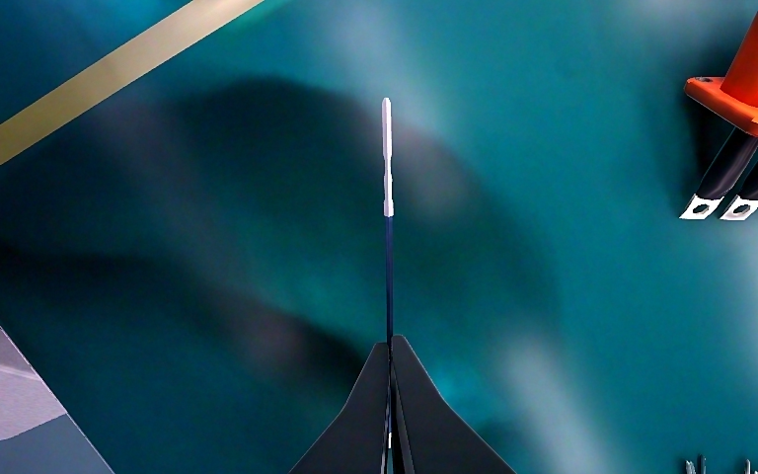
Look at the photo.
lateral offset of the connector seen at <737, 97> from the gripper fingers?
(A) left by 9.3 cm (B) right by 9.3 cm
B
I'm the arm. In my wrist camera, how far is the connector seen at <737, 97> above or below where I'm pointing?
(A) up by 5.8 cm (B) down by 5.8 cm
A
